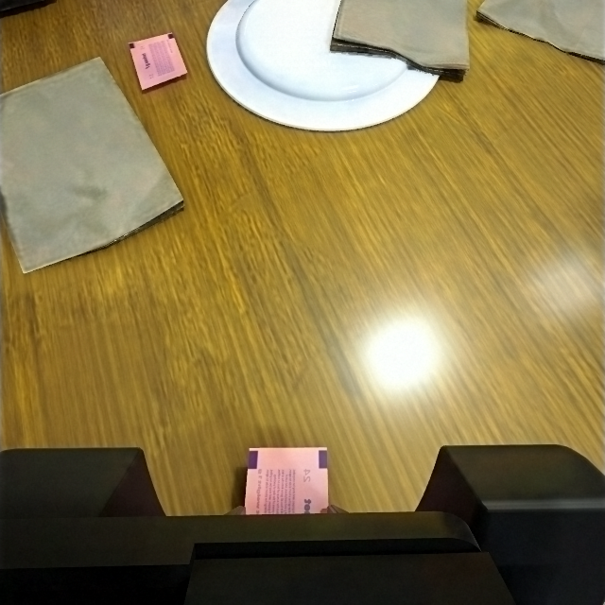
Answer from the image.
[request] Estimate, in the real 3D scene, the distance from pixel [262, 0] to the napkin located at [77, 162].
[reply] 196 millimeters
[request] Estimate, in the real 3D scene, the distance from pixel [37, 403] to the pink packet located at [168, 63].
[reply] 252 millimeters
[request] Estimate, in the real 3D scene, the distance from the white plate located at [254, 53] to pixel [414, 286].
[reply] 211 millimeters
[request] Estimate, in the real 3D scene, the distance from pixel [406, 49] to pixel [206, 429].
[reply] 297 millimeters
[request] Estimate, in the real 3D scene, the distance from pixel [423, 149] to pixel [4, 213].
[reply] 277 millimeters
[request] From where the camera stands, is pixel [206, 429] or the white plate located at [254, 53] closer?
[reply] Pixel [206, 429]
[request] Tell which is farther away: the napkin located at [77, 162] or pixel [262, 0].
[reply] Pixel [262, 0]
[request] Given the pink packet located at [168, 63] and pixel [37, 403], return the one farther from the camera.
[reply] The pink packet located at [168, 63]
